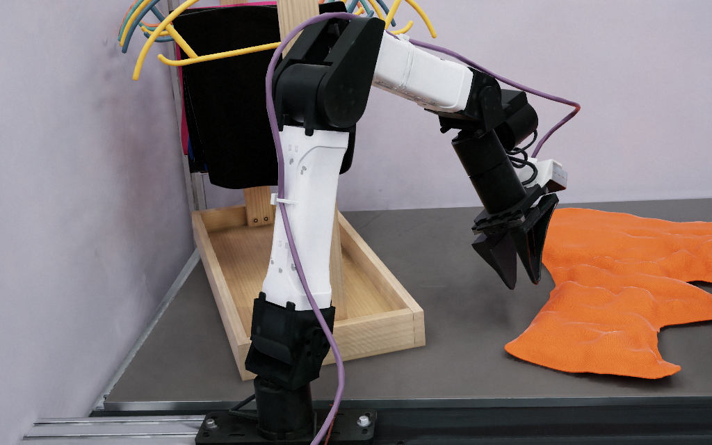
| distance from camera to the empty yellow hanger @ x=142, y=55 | 1.1 meters |
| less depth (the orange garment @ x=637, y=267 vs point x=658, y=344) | point x=658, y=344 |
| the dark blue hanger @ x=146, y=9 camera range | 1.3 meters |
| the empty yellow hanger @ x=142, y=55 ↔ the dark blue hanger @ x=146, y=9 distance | 0.2 meters |
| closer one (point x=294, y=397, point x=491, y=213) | point x=294, y=397 |
